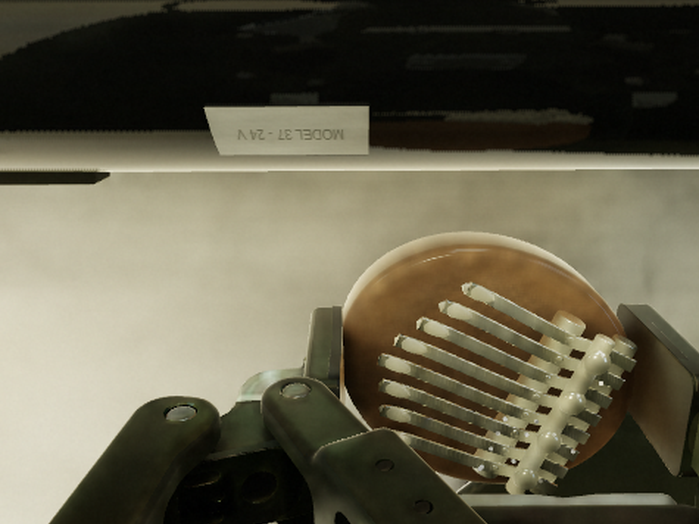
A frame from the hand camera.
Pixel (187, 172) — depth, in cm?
Its depth is about 20.5 centimetres.
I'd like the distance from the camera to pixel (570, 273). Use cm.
Depth: 14.4 centimetres.
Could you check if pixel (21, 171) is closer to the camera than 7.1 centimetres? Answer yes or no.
No.
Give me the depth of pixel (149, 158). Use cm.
Maybe 14.1 centimetres.
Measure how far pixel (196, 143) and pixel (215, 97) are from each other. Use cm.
Approximately 1.4 centimetres.
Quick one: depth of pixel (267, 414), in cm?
That's 11.4 centimetres.
